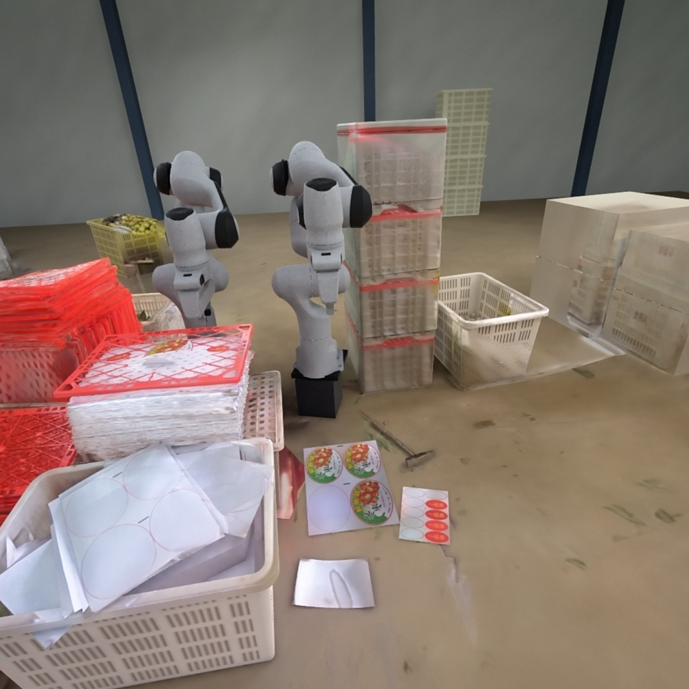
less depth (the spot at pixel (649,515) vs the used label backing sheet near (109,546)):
The used label backing sheet near (109,546).
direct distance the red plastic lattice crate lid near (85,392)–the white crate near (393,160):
1071 millimetres.
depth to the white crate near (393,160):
1323 millimetres.
